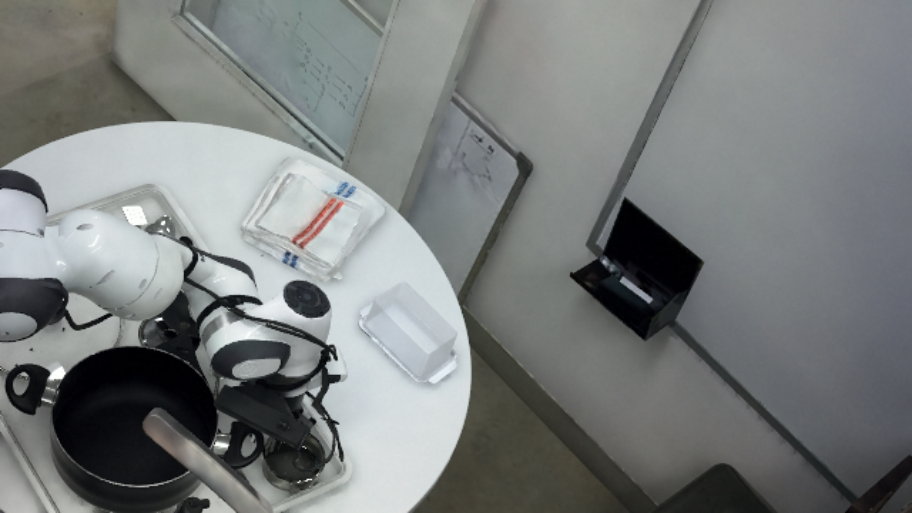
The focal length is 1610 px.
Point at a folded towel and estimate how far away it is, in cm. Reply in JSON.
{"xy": [307, 231], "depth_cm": 275.2}
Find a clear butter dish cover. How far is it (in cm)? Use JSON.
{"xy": [413, 349], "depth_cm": 262.7}
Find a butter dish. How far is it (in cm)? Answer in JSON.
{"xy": [431, 378], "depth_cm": 265.3}
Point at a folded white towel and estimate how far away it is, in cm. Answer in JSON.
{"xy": [366, 221], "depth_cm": 282.7}
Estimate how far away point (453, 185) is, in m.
3.422
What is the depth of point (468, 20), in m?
3.006
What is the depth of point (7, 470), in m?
2.371
